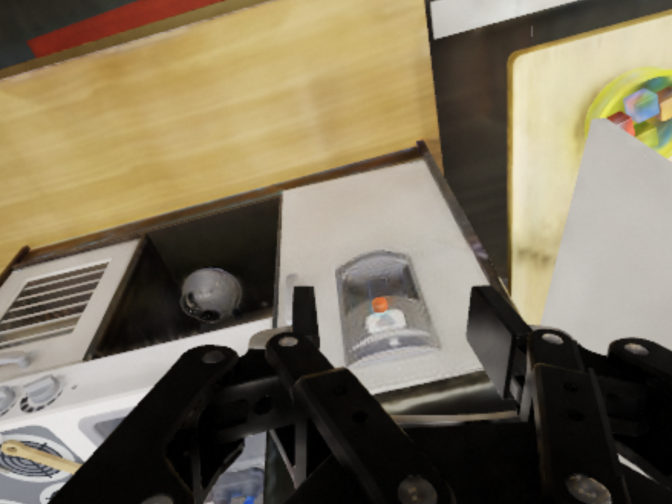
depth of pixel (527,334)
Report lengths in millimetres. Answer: about 130 mm
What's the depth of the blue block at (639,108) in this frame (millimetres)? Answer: about 562 mm
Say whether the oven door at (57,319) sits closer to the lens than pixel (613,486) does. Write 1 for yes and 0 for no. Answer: 0
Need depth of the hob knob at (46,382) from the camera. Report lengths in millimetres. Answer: about 644 mm
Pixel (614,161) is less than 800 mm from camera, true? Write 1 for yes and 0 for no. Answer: 1
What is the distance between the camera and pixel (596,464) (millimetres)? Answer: about 74 mm
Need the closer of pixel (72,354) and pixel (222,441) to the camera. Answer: pixel (222,441)
